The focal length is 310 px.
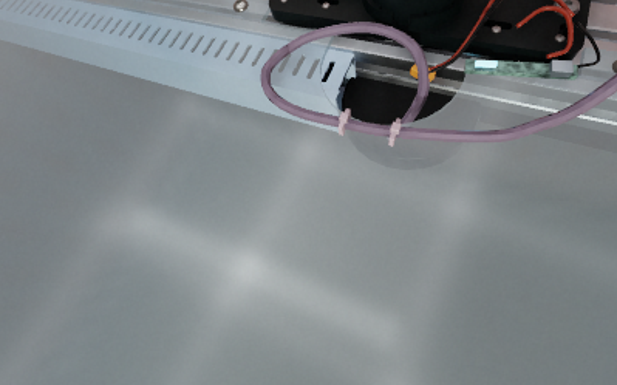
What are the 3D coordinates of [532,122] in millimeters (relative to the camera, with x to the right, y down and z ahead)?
(114, -38, 154)

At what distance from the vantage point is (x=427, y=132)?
0.541 ft

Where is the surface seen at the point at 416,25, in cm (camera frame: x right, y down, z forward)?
(6.8, -10.7, 18.6)

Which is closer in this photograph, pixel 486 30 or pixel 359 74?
pixel 486 30

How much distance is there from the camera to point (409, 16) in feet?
0.605

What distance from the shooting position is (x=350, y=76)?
230mm

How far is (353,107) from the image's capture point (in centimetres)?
22.2

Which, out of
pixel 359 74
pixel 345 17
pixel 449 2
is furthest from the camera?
pixel 359 74

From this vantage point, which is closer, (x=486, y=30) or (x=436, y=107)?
(x=486, y=30)

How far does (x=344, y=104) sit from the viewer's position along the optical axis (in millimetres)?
224

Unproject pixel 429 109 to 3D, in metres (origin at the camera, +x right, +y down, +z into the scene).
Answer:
(0.083, -0.062, 0.209)

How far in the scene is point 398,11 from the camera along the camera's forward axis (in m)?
0.184

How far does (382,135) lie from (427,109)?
0.060m

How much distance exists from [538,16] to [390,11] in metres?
0.086

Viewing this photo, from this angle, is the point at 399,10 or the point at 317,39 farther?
the point at 317,39

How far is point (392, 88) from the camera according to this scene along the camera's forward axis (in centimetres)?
22.0

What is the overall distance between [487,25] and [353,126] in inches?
4.24

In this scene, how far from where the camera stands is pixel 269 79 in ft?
0.657

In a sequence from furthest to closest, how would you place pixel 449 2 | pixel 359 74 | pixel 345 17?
pixel 359 74 → pixel 345 17 → pixel 449 2

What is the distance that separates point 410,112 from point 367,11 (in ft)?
0.257

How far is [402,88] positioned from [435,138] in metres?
0.071

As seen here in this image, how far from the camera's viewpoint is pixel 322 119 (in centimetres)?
18.1

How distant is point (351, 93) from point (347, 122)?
6.1cm
